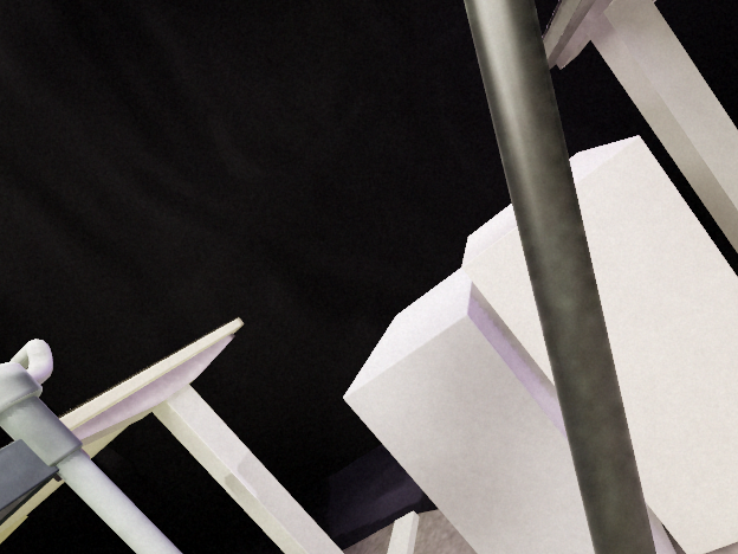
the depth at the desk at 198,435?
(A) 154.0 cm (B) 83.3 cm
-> (B) 83.3 cm
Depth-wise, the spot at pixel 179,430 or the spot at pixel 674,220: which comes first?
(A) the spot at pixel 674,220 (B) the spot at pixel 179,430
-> (A) the spot at pixel 674,220
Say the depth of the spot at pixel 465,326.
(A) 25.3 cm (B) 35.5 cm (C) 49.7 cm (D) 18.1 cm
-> (C) 49.7 cm
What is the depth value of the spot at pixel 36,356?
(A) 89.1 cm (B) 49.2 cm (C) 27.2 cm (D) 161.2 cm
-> (B) 49.2 cm
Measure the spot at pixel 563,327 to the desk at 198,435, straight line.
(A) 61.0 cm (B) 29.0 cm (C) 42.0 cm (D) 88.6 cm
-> (D) 88.6 cm
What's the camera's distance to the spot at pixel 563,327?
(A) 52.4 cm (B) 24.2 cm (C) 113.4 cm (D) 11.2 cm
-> (D) 11.2 cm
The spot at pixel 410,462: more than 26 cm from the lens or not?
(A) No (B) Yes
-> (B) Yes
